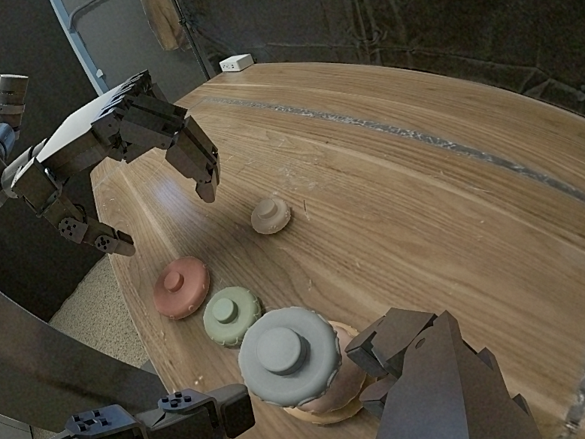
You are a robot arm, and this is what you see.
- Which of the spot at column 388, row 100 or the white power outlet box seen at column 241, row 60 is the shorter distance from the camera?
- The spot at column 388, row 100.
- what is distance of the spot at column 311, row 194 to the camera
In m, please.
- 0.366 m.
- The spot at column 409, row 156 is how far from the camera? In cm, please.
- 35.5 cm.
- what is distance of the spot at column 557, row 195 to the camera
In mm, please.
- 230 mm.
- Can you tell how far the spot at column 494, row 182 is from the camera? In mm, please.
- 280 mm.
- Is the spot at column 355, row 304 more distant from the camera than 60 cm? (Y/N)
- N.
